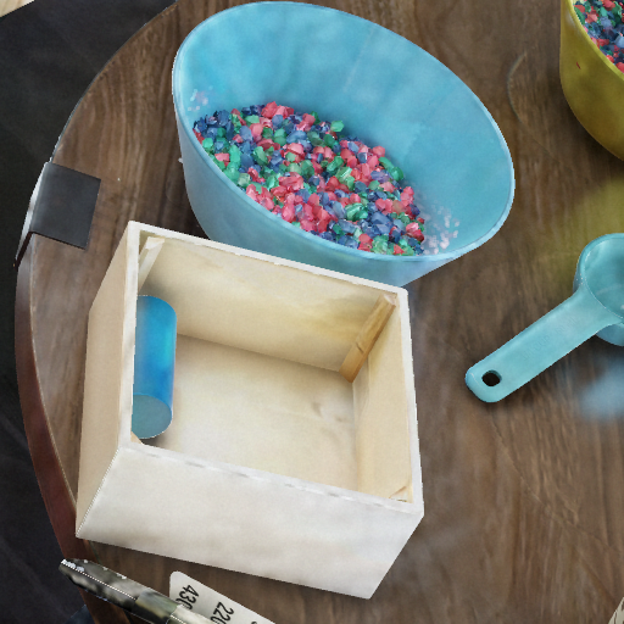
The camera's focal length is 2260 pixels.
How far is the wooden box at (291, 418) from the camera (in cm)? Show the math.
True size ~ 14.7 cm
Opposite edges: (85, 375), (418, 445)
Apparent size = sqrt((418 - 85)**2 + (445 - 375)**2) = 340 px
Depth = focal length * true size / apparent size = 2260 * 14.7 / 340 = 97.7 cm
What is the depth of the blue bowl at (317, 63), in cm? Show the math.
True size ~ 17.1 cm
Opposite edges: (174, 100), (514, 184)
Apparent size = sqrt((514 - 174)**2 + (184 - 100)**2) = 350 px
Depth = focal length * true size / apparent size = 2260 * 17.1 / 350 = 110.4 cm
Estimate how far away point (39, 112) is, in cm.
270.0
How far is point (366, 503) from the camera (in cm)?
92.6
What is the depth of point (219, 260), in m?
1.000
